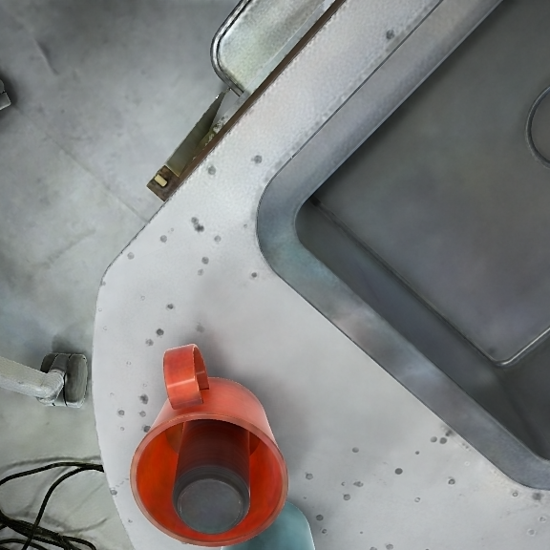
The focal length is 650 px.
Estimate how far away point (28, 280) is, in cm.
87.2
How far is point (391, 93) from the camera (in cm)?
22.8
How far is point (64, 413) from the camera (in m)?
0.935
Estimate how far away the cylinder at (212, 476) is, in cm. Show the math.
Actual span ≈ 2.7 cm
Opposite edges: (174, 476), (250, 476)
Span in the image = 250 - 174 = 76 px
Depth = focal length × actual span / span in the image = 650 × 2.7 / 76 = 23.1 cm
